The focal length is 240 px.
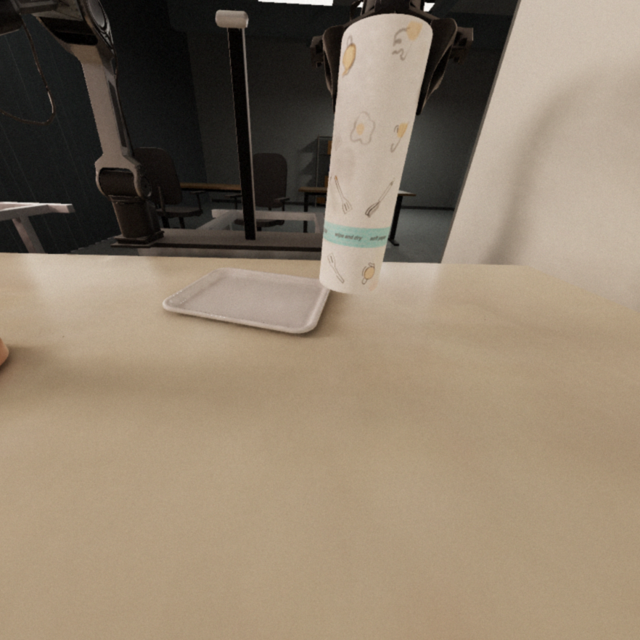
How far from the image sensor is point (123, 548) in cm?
15.8

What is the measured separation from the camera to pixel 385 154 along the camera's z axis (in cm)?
22.6

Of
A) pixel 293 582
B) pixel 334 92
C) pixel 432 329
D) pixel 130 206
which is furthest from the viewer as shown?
pixel 130 206

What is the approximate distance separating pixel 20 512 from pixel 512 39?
4.491ft

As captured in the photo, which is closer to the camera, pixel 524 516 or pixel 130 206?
pixel 524 516

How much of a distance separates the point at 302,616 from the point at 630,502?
0.252 m

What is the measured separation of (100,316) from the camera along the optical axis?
0.360 meters

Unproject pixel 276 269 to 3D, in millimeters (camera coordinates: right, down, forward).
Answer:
(-110, -130, 571)

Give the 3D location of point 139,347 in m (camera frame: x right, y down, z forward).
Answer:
(-0.238, 0.032, 0.309)

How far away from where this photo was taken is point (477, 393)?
0.291m

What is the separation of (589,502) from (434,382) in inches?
5.18

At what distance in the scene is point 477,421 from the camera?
261 mm

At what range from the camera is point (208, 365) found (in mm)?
293

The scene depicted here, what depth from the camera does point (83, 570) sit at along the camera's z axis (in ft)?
0.487

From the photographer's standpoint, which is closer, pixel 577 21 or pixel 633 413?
pixel 633 413

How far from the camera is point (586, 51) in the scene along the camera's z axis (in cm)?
53.3

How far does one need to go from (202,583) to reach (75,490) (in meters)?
0.118

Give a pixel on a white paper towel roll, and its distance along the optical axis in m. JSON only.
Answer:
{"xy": [379, 66], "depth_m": 0.190}

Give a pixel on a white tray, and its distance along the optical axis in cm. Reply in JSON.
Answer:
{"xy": [257, 289], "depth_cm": 46.9}
